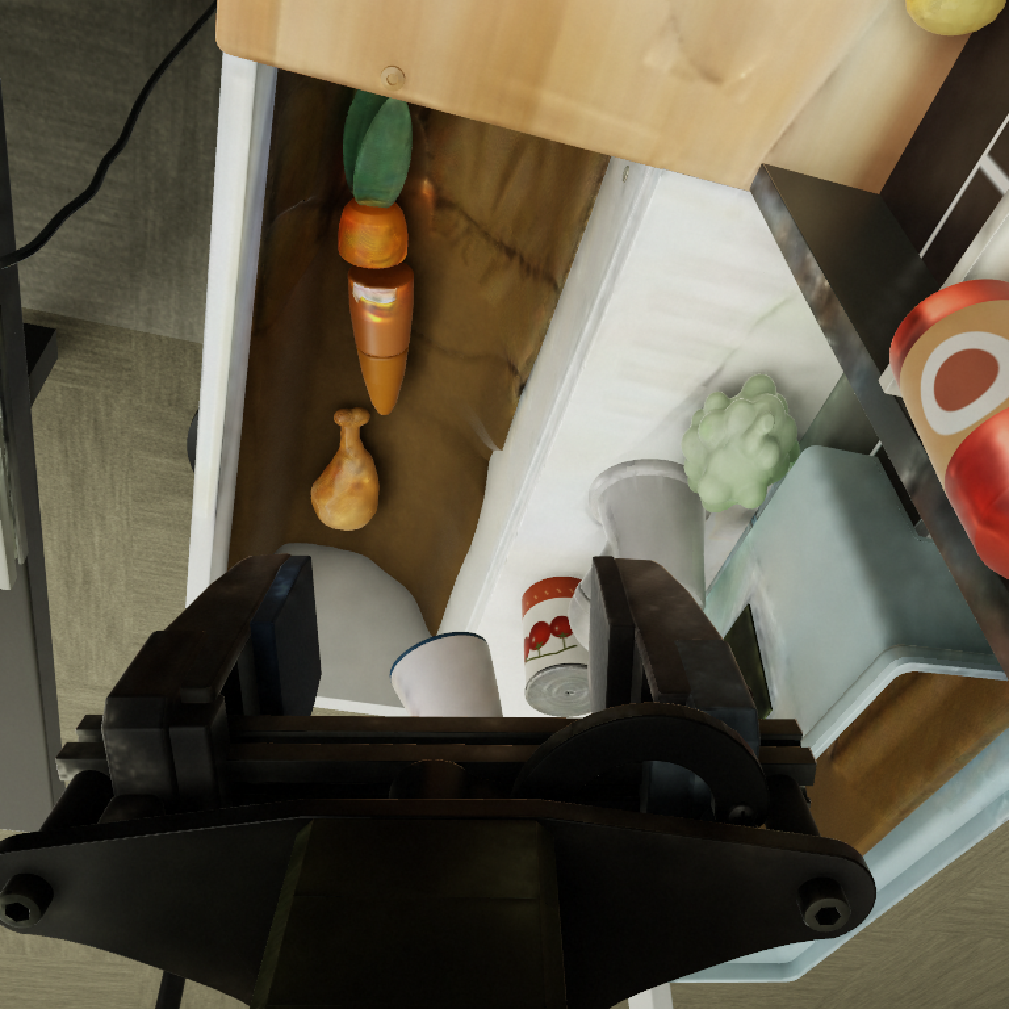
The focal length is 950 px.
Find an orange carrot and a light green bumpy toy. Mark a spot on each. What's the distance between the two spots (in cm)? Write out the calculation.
Orange carrot: pixel (389, 134), depth: about 43.2 cm
Light green bumpy toy: pixel (746, 435), depth: about 38.2 cm
Gap across the image: about 20.6 cm
Depth gap = 43.2 - 38.2 = 5.0 cm
Total distance = sqrt(gap across the image^2 + depth gap^2) = sqrt(20.6^2 + 5.0^2) = 21.2 cm
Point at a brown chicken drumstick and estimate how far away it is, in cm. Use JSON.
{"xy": [356, 477], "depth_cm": 59.2}
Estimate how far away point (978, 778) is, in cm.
36.0
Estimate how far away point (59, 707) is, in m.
1.549
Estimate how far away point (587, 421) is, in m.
0.423
